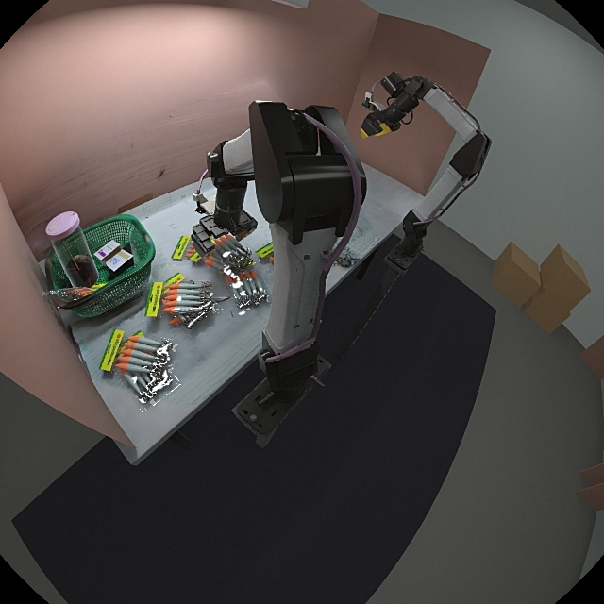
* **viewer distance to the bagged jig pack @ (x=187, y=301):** 543 mm
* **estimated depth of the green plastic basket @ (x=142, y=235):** 589 mm
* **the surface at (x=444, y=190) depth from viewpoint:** 636 mm
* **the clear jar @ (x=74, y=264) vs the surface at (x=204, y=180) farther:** the surface at (x=204, y=180)
